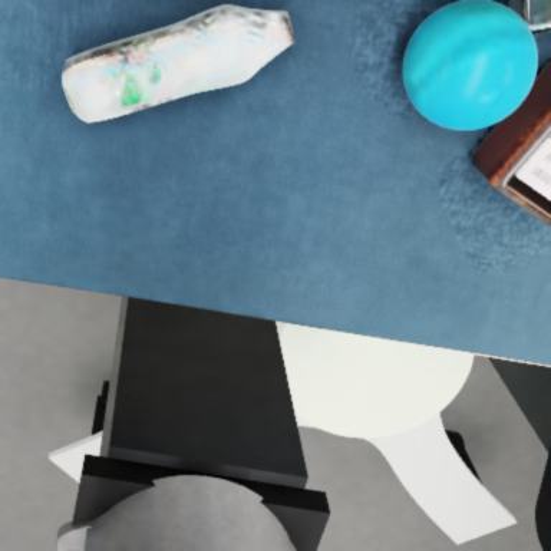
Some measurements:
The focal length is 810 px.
[request] How far away from the fingertips is the white container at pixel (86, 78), in centimeters? Roughly is fine. Leave out the unit.
[reply] 31
[request] Before grasping the spot at pixel (131, 482), what lateral and vertical alignment move is needed, in centimeters? Roughly is fine. Leave out the unit. Positive means right and down.
[reply] [-5, 28]
[request] distance from camera to the blue ball, in centimeters? Roughly is fine. Leave out the unit.
[reply] 37
